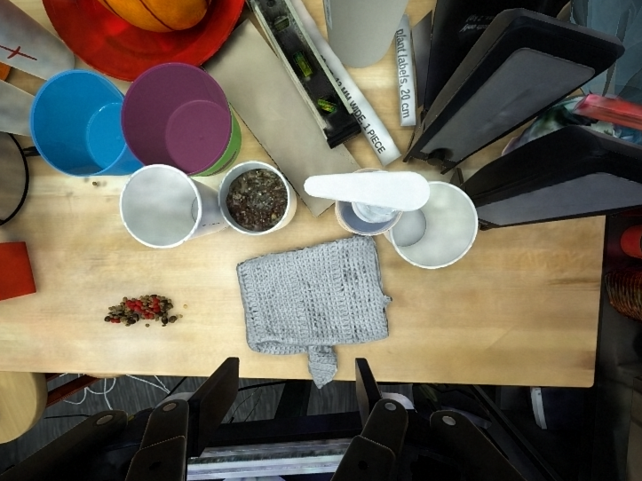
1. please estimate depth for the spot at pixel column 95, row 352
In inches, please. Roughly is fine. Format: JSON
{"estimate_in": 13}
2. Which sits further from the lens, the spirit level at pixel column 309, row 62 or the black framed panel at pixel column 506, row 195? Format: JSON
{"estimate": "spirit level"}
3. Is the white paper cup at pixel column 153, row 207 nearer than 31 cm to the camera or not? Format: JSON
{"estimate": true}
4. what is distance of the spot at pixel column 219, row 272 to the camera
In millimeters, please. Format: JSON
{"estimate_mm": 305}
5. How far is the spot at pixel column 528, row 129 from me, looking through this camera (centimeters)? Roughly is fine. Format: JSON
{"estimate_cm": 21}
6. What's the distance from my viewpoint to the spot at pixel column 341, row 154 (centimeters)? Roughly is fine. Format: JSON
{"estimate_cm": 26}
